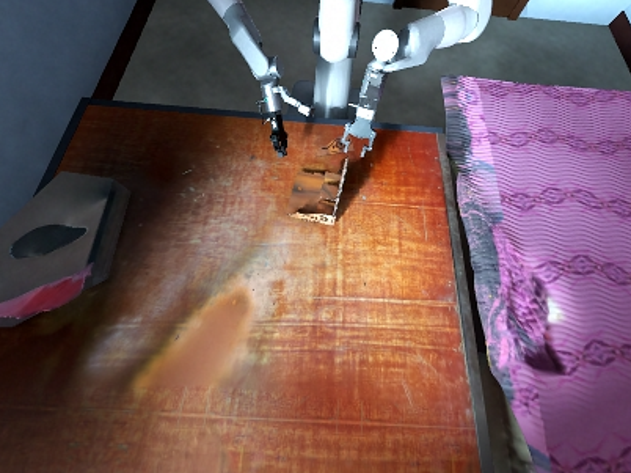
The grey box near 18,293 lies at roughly 75.8 cm from the camera.
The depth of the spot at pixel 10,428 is 73.4 cm.
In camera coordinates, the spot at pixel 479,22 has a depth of 69.1 cm.
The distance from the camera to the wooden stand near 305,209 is 93.7 cm.
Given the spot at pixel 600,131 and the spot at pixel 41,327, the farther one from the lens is the spot at pixel 600,131.
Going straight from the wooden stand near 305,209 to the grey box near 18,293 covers 84.8 cm.
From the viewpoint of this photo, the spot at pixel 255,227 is 92.6 cm away.
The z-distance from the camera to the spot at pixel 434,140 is 105.9 cm.
